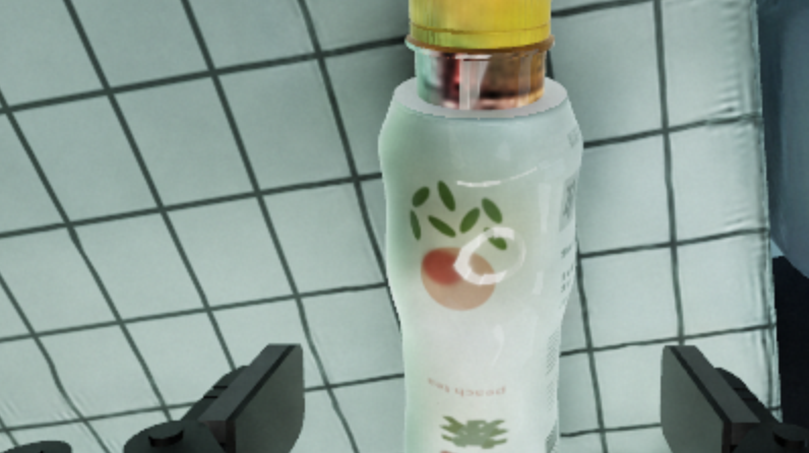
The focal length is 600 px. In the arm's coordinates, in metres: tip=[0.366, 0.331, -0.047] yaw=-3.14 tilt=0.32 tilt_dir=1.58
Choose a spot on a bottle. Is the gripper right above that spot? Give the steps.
Bottle: at (482, 204)
Where the gripper would land: (484, 313)
Offset right in the picture ≈ -0.001 m
Offset up in the picture ≈ 0.034 m
Picture right, in the arm's axes = (cos(yaw), sin(yaw)) = (cos(-3.14), sin(-3.14)) = (-1.000, -0.002)
Picture up, in the arm's axes = (-sin(yaw), cos(yaw)) = (0.002, -1.000)
Move = offset right × picture right + offset up × picture up = -0.001 × (-1.000, -0.002) + 0.034 × (0.002, -1.000) = (0.001, -0.034) m
New position = tip + move = (0.366, 0.331) + (0.001, -0.034) = (0.367, 0.297) m
Length of the move = √(0.001² + (-0.034)²) = 0.034 m
Lined up (within 0.02 m)? 0.034 ≥ 0.02, so no
